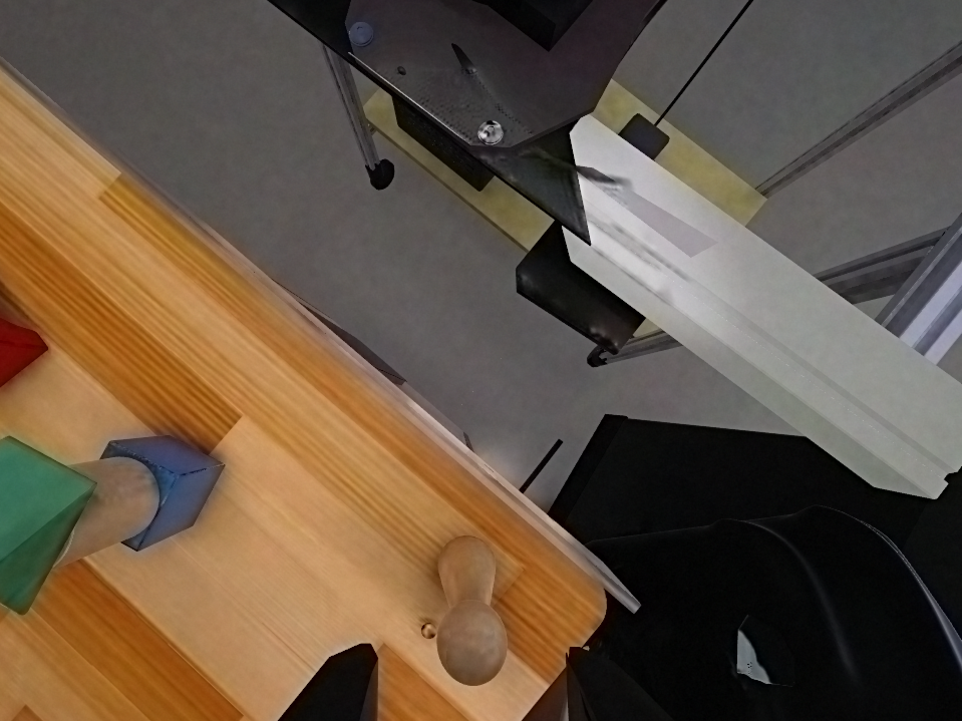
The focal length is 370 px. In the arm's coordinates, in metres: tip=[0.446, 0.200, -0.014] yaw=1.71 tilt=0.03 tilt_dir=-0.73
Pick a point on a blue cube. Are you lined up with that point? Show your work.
Blue cube: at (174, 474)
Going straight down, the gripper lands at: (469, 672)
Gap right in the image ≈ -0.105 m
Gap up in the image ≈ 0.045 m
Image right, in the arm's axes = (cos(yaw), sin(yaw)) = (cos(1.71), sin(1.71)) = (-0.139, 0.990)
Image up, in the arm's axes = (-sin(yaw), cos(yaw)) = (-0.990, -0.139)
Move = gap right × image right + gap up × image up = -0.105 × (-0.139, 0.990) + 0.045 × (-0.990, -0.139) = (-0.030, -0.110) m
Target = tip + move = (0.446, 0.200) + (-0.030, -0.110) = (0.416, 0.090) m
Length of the move = √((-0.030)² + (-0.110)²) = 0.114 m
Lined up (within 0.02 m)? 0.114 ≥ 0.02, so no
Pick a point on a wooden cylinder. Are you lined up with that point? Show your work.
Wooden cylinder: at (128, 487)
Going straight down, the gripper lands at: (469, 672)
Gap right in the image ≈ -0.110 m
Gap up in the image ≈ 0.043 m
Image right, in the arm's axes = (cos(yaw), sin(yaw)) = (cos(1.71), sin(1.71)) = (-0.139, 0.990)
Image up, in the arm's axes = (-sin(yaw), cos(yaw)) = (-0.990, -0.139)
Move = gap right × image right + gap up × image up = -0.110 × (-0.139, 0.990) + 0.043 × (-0.990, -0.139) = (-0.027, -0.115) m
Target = tip + move = (0.446, 0.200) + (-0.027, -0.115) = (0.419, 0.085) m
Length of the move = √((-0.027)² + (-0.115)²) = 0.118 m
Lined up (within 0.02 m)? 0.118 ≥ 0.02, so no
